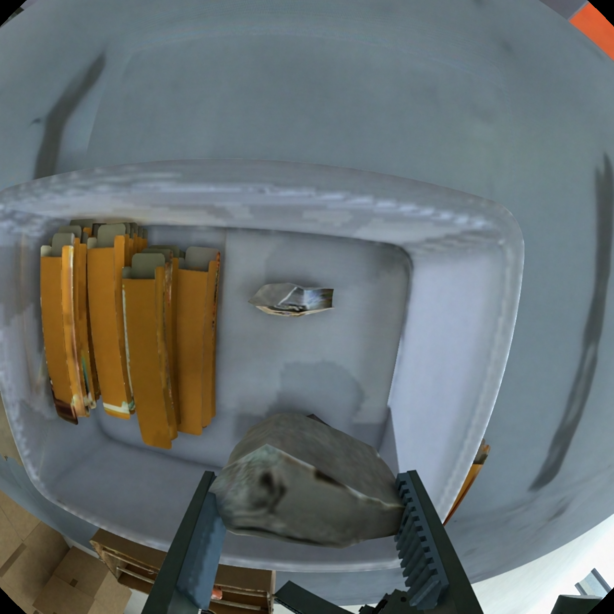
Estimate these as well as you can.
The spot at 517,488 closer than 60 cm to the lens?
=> Yes
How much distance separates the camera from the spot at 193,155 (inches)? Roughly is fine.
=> Approx. 7 in
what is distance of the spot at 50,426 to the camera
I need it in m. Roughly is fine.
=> Approx. 0.15 m
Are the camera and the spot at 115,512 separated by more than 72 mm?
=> Yes
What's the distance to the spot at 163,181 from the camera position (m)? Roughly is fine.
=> Approx. 0.10 m
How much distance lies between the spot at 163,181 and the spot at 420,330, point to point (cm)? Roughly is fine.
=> Approx. 17 cm
